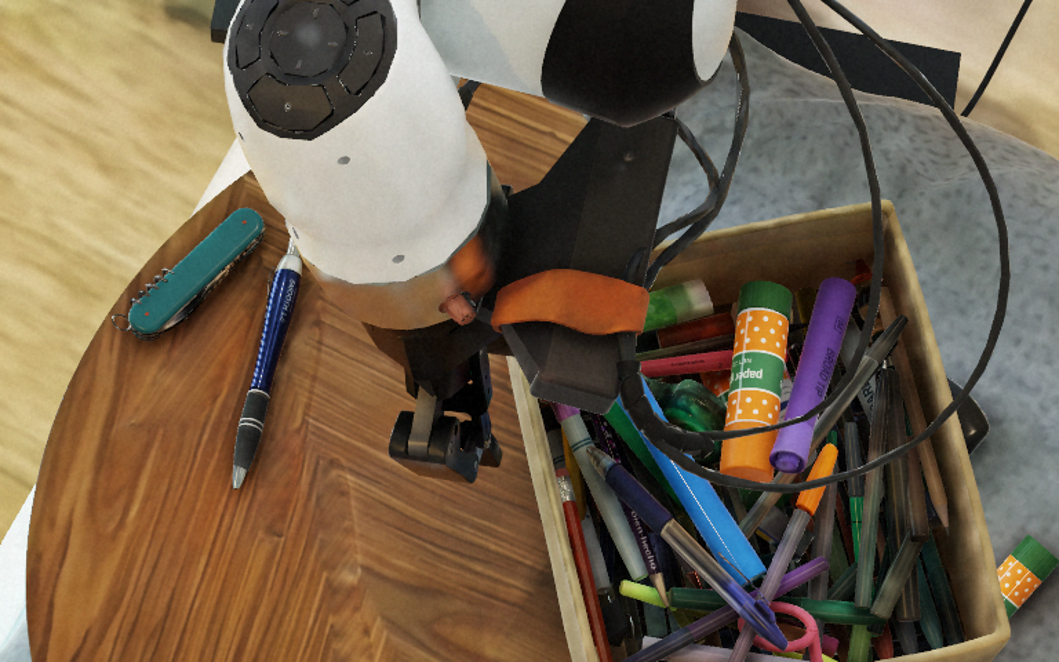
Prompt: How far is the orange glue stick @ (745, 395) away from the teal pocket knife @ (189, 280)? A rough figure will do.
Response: 0.3 m

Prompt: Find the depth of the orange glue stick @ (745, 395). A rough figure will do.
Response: 1.6 m

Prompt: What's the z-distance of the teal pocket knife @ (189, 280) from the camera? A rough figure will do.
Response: 1.7 m

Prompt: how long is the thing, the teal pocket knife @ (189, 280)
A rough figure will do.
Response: 0.1 m

